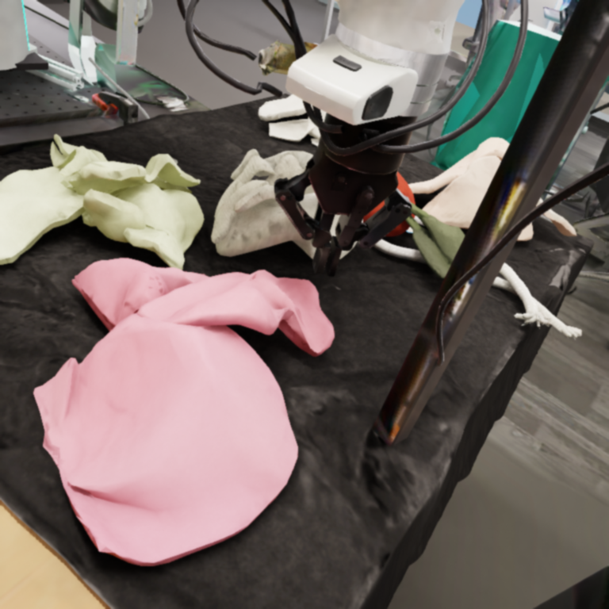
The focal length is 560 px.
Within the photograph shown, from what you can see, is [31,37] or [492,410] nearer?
[492,410]

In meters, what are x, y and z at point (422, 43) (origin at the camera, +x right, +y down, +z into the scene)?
(0.082, -0.182, 0.391)

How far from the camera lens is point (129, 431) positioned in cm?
38.5

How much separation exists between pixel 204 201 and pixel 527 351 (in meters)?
0.464

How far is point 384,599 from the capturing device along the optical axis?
427 mm

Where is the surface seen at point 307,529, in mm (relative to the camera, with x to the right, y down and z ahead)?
(2, 154, 384)

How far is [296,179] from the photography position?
49.8 centimetres

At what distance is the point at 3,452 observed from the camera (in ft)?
1.229

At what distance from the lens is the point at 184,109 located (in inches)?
38.47

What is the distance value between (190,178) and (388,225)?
25.4 centimetres

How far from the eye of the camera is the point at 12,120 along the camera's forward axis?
2.565 ft

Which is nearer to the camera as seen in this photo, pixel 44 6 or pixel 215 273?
pixel 215 273

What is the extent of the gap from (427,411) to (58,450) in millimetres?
297

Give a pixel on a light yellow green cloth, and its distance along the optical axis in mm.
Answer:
(135, 212), 553 mm

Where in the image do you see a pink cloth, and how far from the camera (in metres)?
(186, 429), 0.370 metres

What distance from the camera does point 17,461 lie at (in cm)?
37.2

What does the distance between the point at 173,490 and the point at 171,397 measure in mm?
61

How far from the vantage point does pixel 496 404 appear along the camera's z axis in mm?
733

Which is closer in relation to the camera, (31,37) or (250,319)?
(250,319)

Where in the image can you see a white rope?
[515, 283]
